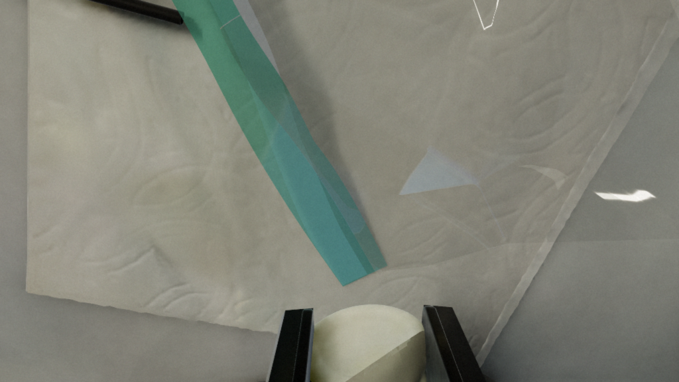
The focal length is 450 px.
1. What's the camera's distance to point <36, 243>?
About 15.1 centimeters
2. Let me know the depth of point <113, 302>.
About 16.4 centimeters
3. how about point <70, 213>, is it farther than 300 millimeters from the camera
No
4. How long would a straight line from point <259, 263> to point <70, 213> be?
About 6.4 centimeters
